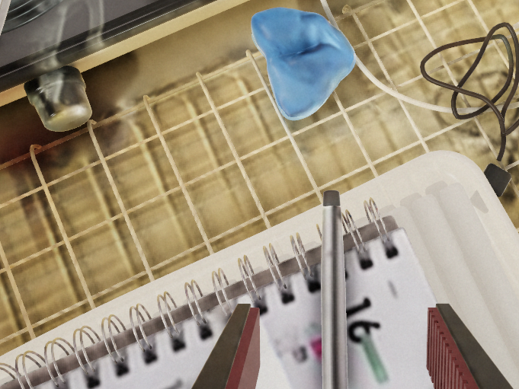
alignment offset from the gripper axis to the thin black cable @ (505, 41) (centimeters; positive means right and down): +10.4, -11.0
in-plane offset from the gripper's centerline to the silver pen @ (332, 354) (centimeters; use signs: + is right and down): -0.3, +2.7
camera-to-silver pen @ (332, 354) distance (centimeters): 24.0
fingertip-to-pixel (103, 246) distance (centimeters): 20.2
the thin black cable @ (505, 41) depth along approach from the jaw tips (centimeters): 16.4
